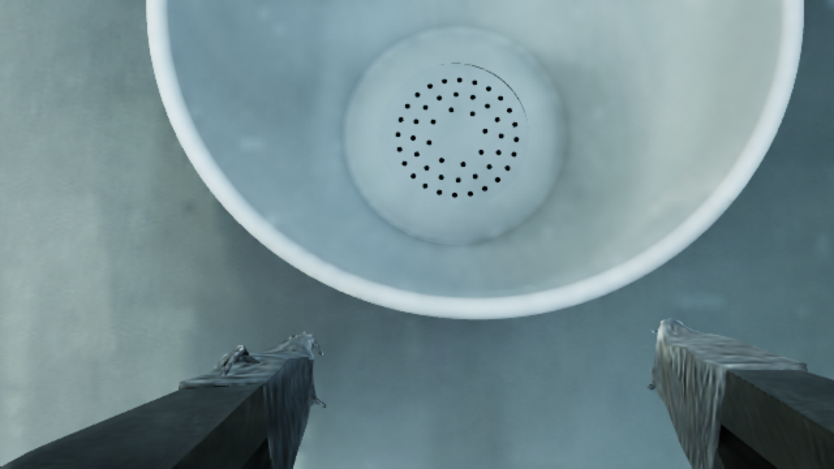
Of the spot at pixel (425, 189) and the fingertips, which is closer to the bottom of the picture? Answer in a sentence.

The fingertips are nearer the bottom of the picture than the spot at pixel (425, 189).

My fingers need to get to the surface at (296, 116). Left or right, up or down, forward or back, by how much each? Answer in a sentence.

Using the gripper's own axes, the move from the fingertips to the surface at (296, 116) is 1.9 in to the left, 0.5 in up and 3.9 in forward.

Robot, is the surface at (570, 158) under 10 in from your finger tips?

yep

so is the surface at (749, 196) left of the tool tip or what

nope

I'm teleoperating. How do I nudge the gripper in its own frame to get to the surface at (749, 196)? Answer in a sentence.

The TCP reaches the surface at (749, 196) after a tool-frame translation of 3.7 in to the right, 0.7 in down and 4.3 in forward.

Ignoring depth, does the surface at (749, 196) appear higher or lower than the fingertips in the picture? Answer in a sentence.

In the picture, the surface at (749, 196) appears higher than the fingertips.

